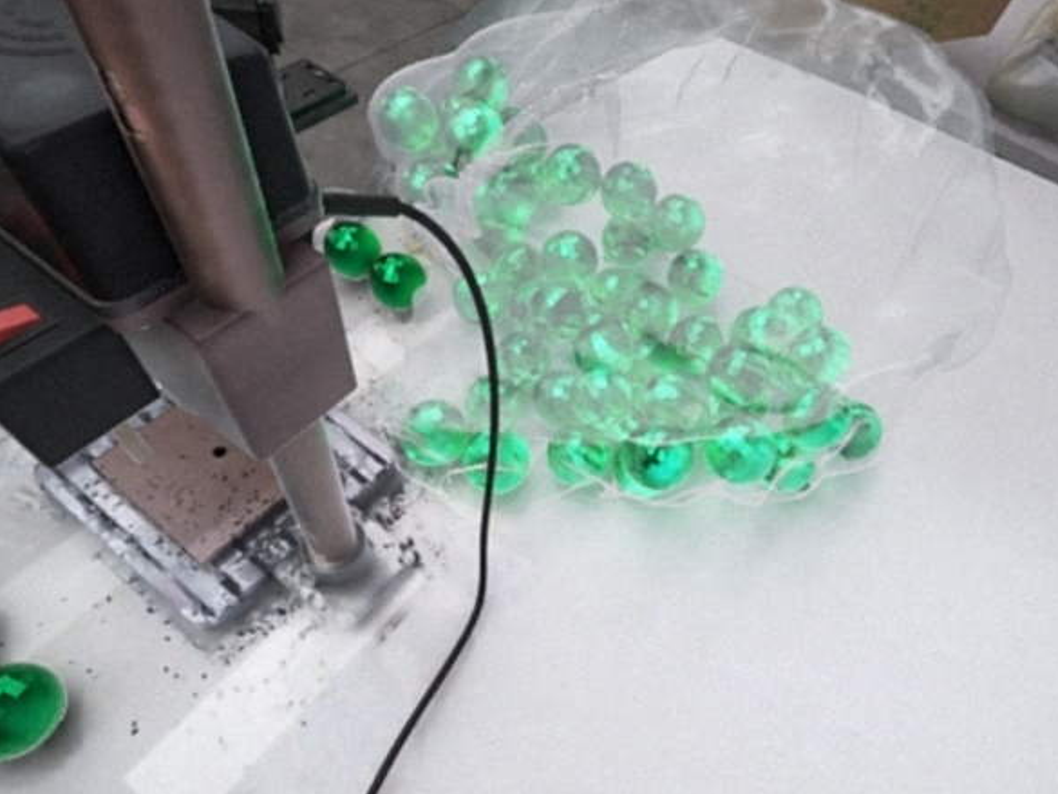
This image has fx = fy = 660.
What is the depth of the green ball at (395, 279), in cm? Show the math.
Real size ≈ 4.8 cm
Endpoints: (381, 303), (410, 255)
Size in the image = sqrt((410 - 381)^2 + (303 - 255)^2) = 56 px
Distance from the camera = focal length * real size / size in the image = 660 * 4.8 / 56 = 56.6 cm
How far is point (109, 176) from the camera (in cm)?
17.8
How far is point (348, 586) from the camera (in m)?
0.446
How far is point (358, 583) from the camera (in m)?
0.448
